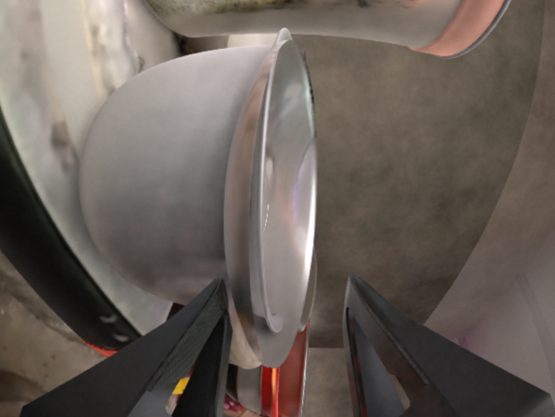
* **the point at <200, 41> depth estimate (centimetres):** 31.8
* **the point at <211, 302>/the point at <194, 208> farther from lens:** point at <194, 208>
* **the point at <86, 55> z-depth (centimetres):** 13.3
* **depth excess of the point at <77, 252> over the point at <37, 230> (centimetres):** 2.3
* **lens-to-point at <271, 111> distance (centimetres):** 18.5
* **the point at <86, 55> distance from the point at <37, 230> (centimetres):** 13.0
